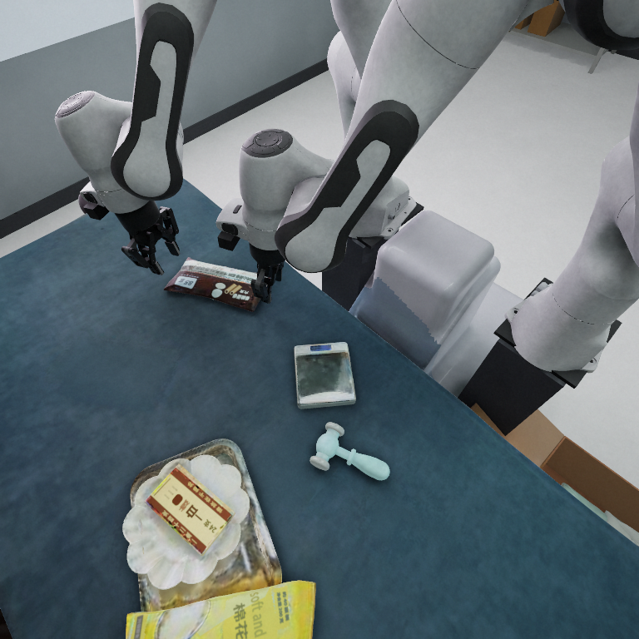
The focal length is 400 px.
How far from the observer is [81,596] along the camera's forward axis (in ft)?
1.818

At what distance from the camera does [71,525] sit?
60.5 cm

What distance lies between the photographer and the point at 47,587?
1.838ft

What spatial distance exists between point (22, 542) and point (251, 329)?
0.489 meters

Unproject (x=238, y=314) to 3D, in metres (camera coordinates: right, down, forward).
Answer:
(-0.170, -0.010, 0.827)

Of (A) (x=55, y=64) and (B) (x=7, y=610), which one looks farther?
(A) (x=55, y=64)

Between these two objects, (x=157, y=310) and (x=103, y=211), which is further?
(x=157, y=310)

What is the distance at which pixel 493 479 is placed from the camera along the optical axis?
2.101ft

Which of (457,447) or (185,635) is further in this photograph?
(457,447)

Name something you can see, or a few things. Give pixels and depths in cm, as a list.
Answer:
- digital scale (325, 377): 72.5 cm
- light blue toy hammer (363, 463): 62.9 cm
- brown snack package (205, 282): 85.0 cm

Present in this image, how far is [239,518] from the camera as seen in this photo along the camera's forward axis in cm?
58.5

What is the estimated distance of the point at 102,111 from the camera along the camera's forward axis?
599 millimetres

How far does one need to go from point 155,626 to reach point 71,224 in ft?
2.932

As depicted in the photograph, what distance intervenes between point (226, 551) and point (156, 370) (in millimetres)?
350

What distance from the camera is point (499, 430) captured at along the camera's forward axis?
968 mm

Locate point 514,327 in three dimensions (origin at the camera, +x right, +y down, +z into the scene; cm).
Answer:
(38.8, 1.6, 78.7)

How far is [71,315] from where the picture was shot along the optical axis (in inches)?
32.59

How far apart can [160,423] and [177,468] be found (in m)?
0.103
